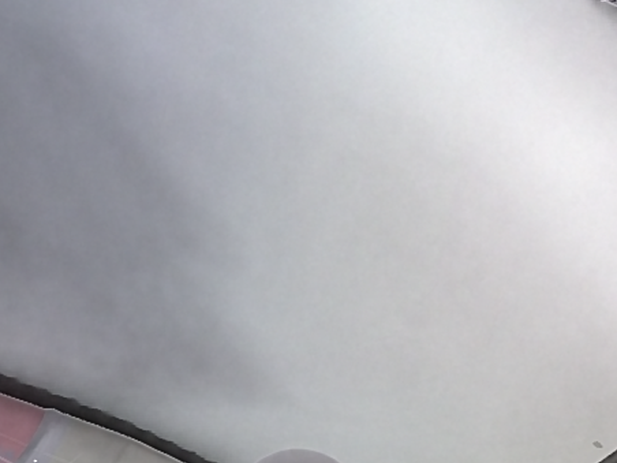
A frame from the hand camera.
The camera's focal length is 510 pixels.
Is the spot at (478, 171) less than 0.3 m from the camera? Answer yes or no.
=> Yes
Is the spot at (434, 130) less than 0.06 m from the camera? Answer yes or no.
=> No
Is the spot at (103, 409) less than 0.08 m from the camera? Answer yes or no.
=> No
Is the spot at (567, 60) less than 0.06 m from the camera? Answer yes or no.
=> No
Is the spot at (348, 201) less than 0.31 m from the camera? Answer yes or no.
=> Yes
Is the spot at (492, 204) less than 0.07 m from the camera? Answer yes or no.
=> No
